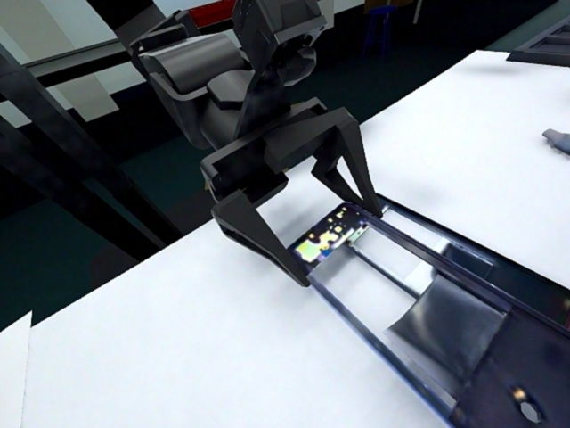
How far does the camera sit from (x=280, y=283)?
7.52 inches

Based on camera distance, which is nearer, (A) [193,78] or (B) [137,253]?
(A) [193,78]

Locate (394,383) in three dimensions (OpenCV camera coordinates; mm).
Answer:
(72, 111, 136)

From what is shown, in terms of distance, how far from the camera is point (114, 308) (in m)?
0.20

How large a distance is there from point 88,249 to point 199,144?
1.60m

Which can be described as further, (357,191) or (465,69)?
(465,69)

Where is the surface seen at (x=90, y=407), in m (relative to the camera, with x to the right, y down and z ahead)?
(-0.143, 0.142, 0.153)

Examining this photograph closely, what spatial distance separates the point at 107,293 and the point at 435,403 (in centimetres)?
27.7

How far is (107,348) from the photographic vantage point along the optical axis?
0.18 meters

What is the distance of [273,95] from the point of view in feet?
0.40

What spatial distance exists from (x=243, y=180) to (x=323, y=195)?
114mm

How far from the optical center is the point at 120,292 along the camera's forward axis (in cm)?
21.0

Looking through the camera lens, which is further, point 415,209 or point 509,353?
point 415,209

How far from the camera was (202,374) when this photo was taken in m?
0.15

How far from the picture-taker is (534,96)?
0.32m

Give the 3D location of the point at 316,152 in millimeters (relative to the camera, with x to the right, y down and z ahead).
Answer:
(28, -54, 183)

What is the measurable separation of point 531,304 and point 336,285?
0.14m

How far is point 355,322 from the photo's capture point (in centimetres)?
12.5

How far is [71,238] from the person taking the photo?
136.3 cm

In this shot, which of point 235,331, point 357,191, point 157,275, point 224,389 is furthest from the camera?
point 357,191

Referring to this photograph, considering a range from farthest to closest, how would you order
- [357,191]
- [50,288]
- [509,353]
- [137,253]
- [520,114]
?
1. [50,288]
2. [137,253]
3. [520,114]
4. [357,191]
5. [509,353]

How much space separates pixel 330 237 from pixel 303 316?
6.9cm
